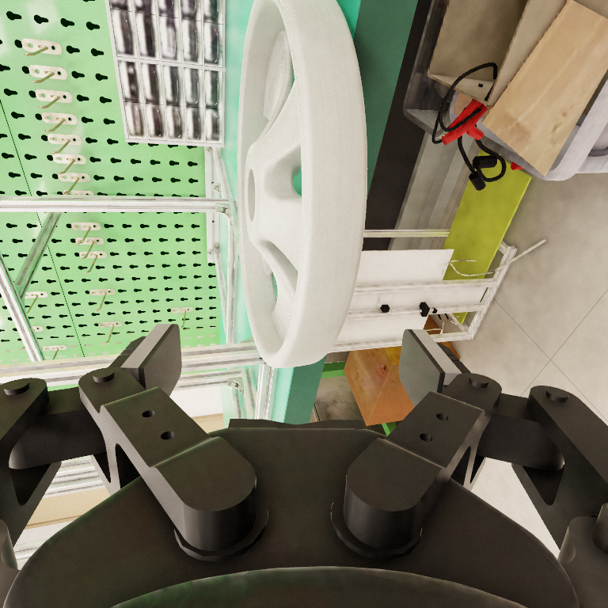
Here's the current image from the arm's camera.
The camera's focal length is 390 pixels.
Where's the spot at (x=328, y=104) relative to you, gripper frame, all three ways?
2.0cm to the right, 9.7cm up and 7.5cm forward in the gripper frame.

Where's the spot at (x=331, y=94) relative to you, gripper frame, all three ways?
2.1cm to the right, 10.2cm up and 7.7cm forward in the gripper frame.

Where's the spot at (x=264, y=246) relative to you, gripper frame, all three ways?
2.1cm to the left, 0.5cm up and 18.4cm forward in the gripper frame.

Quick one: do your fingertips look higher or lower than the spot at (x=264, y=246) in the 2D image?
In the 2D image, the fingertips appear lower than the spot at (x=264, y=246).

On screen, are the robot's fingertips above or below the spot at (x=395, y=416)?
In the image, the robot's fingertips are above the spot at (x=395, y=416).

